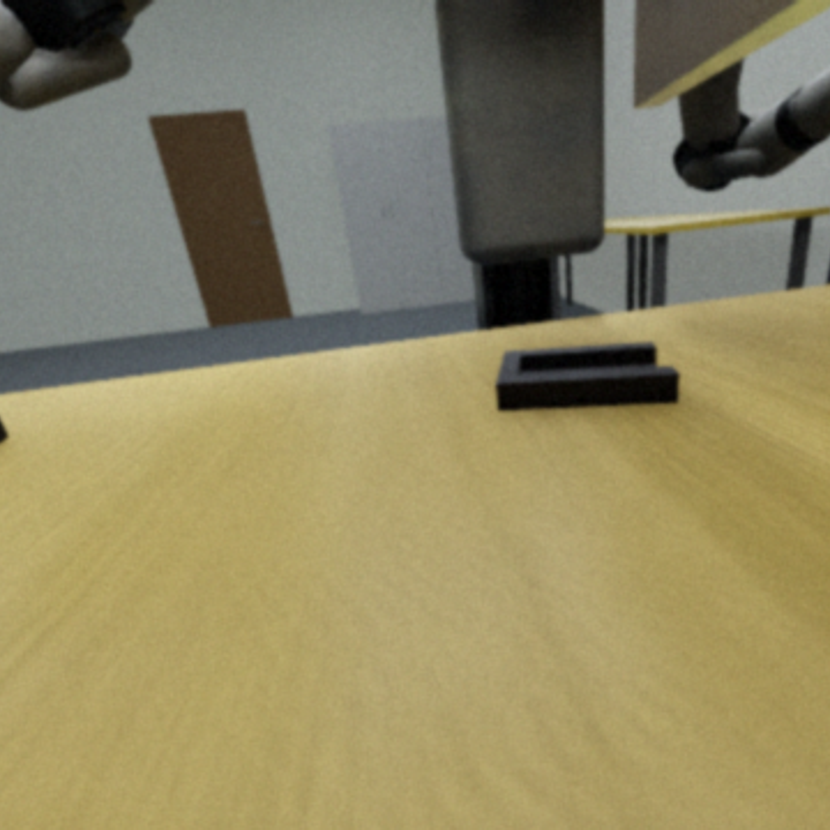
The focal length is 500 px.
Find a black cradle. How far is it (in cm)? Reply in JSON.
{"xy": [595, 386], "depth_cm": 21.6}
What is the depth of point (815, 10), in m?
0.159
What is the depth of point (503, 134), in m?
0.529
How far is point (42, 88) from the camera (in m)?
0.397
